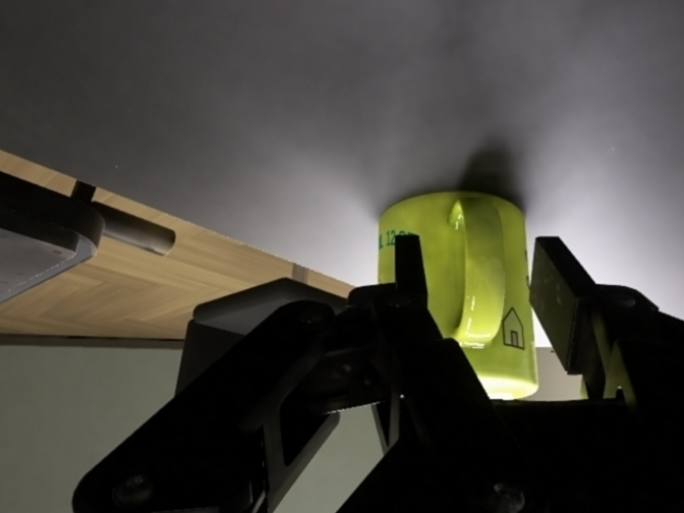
### Measure how far point (327, 233) and point (608, 350) are from each other. Report lengths in cm.
26.2 centimetres.

### Which is more close to camera, point (586, 143) or point (407, 463)?
Point (407, 463).

### Is point (372, 156) less than 41 centimetres away from where the picture was taken?
Yes.

### I need the actual distance from point (314, 148) to point (372, 156), not the on-screen one. Report lengths in cm.
2.8 centimetres.

### which is nearer, point (275, 462) or point (314, 148)
Point (275, 462).

### I want to know how far point (327, 233) is from the camera. Report lengths in cm.
36.0 centimetres.

### Give the depth of point (608, 350) relative to the camera. Report lengths in cm.
10.6 centimetres.

### How far is point (586, 143) away from point (275, 462)? Report lengths in cm.
20.8 centimetres.

